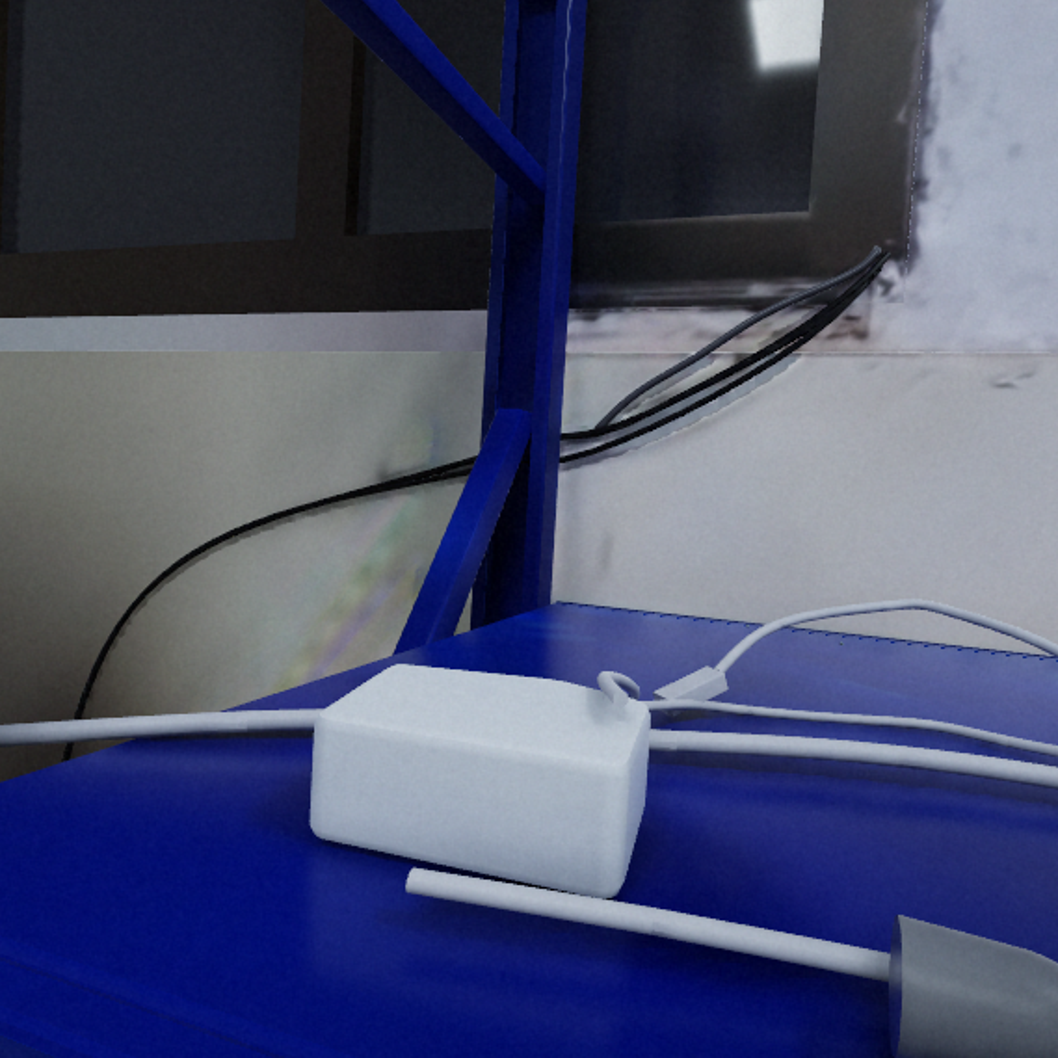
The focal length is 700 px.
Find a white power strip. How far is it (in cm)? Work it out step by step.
Location: (426, 768)
Edge pixels: (314, 732), (645, 803)
Size in pixels = √((645 - 314)² + (803 - 732)²) = 339 px
Actual size ≈ 7.1 cm
Depth = focal length · actual size / size in pixels = 700 · 7.1 / 339 = 14.7 cm
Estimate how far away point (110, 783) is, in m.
0.174
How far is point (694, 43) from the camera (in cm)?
51.1
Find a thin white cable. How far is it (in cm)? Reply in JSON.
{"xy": [740, 709], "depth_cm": 25.9}
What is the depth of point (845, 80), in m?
0.468
